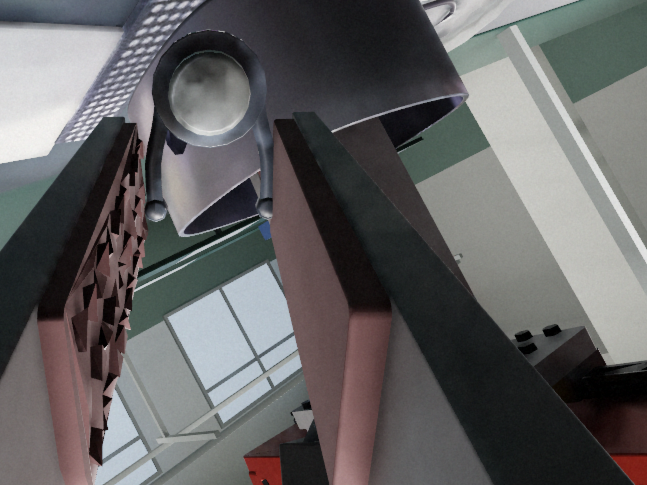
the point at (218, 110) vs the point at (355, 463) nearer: point at (355, 463)
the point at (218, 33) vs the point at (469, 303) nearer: point at (469, 303)
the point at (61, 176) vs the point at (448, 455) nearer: point at (448, 455)
